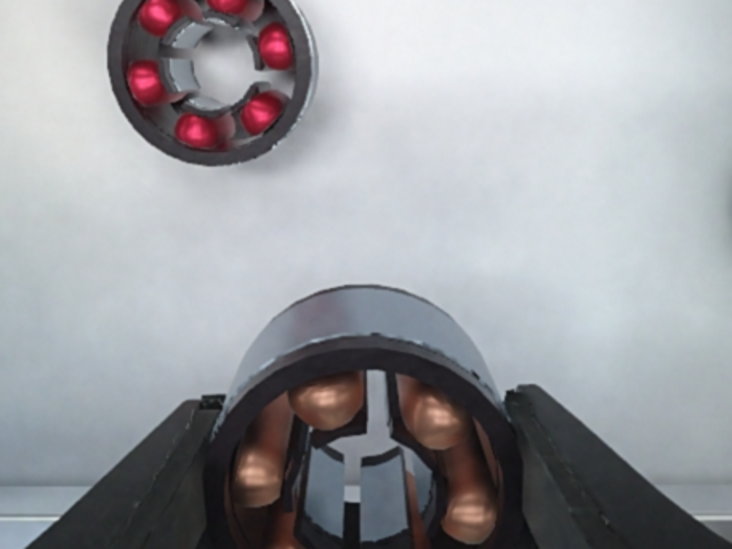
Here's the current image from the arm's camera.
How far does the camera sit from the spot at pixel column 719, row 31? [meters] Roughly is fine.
0.15 meters
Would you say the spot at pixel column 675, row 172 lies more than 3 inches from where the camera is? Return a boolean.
true
